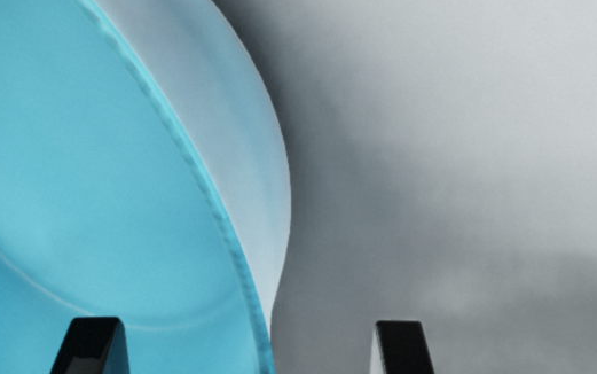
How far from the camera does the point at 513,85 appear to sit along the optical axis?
14.3 cm

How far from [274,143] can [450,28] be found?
42 millimetres

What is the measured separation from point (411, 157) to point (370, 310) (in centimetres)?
4.5

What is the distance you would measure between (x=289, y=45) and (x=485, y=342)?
8.3 centimetres

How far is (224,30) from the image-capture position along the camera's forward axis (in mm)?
148

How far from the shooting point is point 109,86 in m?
0.181

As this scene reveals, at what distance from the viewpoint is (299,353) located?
0.201 metres

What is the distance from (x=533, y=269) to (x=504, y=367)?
29 millimetres

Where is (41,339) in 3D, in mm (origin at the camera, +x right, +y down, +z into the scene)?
(-77, 46, 220)

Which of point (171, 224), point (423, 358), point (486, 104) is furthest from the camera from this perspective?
point (171, 224)

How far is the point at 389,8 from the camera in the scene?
145 mm

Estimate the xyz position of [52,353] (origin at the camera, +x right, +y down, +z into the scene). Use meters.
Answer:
(-0.073, 0.049, 0.217)

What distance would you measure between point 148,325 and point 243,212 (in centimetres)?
11.5

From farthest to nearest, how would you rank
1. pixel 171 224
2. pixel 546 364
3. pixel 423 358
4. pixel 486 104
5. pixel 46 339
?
pixel 46 339 > pixel 171 224 > pixel 546 364 > pixel 486 104 > pixel 423 358

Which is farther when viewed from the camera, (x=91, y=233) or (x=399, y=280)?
(x=91, y=233)

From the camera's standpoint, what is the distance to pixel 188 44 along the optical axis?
127 millimetres

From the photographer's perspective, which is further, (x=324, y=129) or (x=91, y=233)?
(x=91, y=233)

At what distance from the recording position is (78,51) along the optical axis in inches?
7.06

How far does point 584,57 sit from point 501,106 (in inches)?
0.71

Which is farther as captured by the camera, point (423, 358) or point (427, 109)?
point (427, 109)

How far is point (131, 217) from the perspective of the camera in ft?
0.653

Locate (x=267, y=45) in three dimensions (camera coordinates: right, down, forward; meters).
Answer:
(-0.007, -0.031, 0.160)

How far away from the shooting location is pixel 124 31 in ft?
0.316
